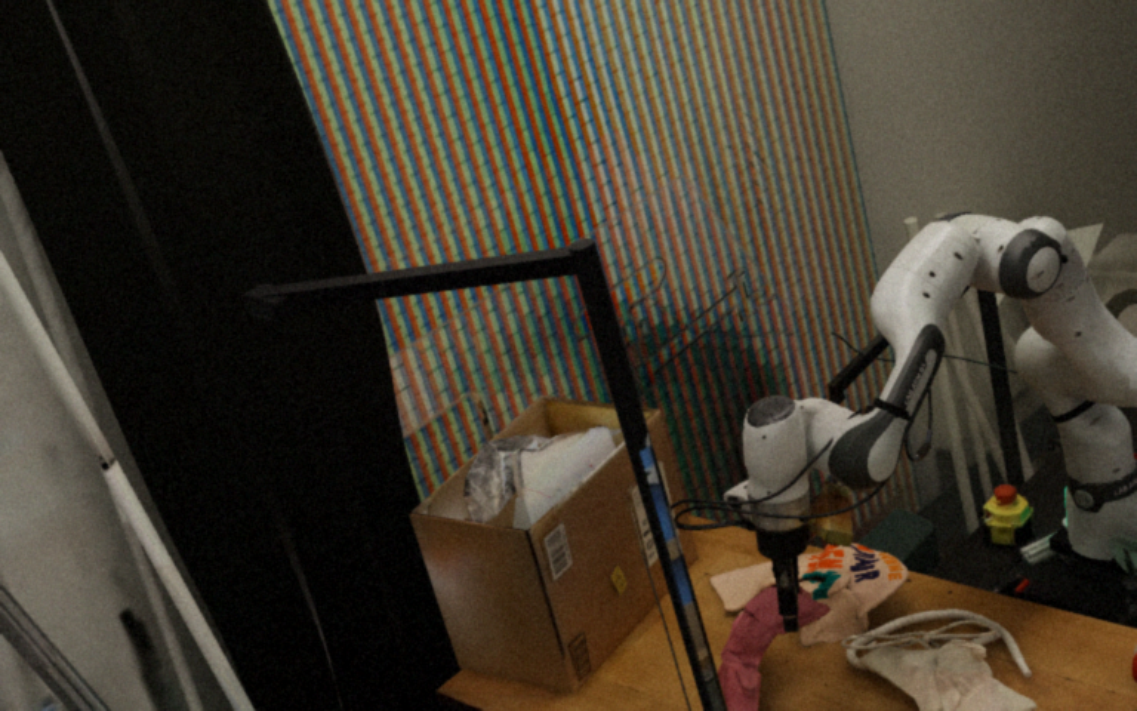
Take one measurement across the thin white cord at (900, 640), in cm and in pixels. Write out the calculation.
Real span ≈ 22.9 cm
Opposite edges: (845, 648), (994, 628)
Span in pixels = √((994 − 845)² + (648 − 628)²) = 150 px
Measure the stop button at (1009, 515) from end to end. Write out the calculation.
Real span ≈ 10.3 cm
Opposite edges: (985, 540), (1025, 500)
Span in pixels = √((1025 − 985)² + (540 − 500)²) = 57 px
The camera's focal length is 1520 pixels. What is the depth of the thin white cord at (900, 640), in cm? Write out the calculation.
Depth = focal length × real span / span in pixels = 1520 × 22.9 / 150 = 232.1 cm
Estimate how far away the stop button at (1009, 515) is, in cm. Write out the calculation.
Depth = focal length × real span / span in pixels = 1520 × 10.3 / 57 = 274.7 cm
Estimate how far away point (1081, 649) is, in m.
2.25
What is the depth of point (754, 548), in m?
2.70
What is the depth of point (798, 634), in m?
2.45
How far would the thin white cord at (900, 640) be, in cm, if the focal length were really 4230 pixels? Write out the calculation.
Depth = focal length × real span / span in pixels = 4230 × 22.9 / 150 = 645.8 cm
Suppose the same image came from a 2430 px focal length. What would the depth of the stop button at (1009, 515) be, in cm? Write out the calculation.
Depth = focal length × real span / span in pixels = 2430 × 10.3 / 57 = 439.1 cm
